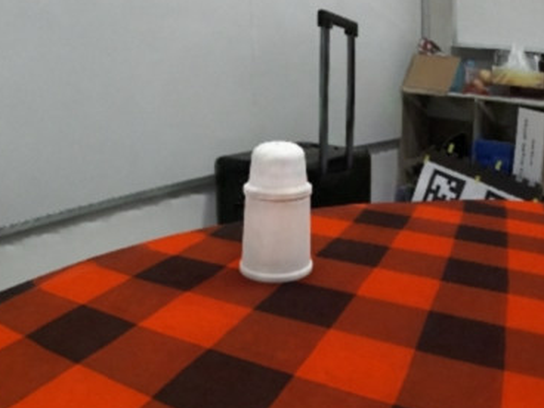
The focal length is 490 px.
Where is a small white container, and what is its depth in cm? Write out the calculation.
Location: (287, 192)
Edge pixels: (275, 141), (275, 282)
Size in pixels = 282 - 141 = 141 px
Physical size: about 7.5 cm
Distance from the camera = focal length * physical size / size in pixels = 490 * 7.5 / 141 = 26.1 cm
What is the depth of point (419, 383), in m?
0.17
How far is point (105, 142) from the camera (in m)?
1.10
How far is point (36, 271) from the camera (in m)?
1.07
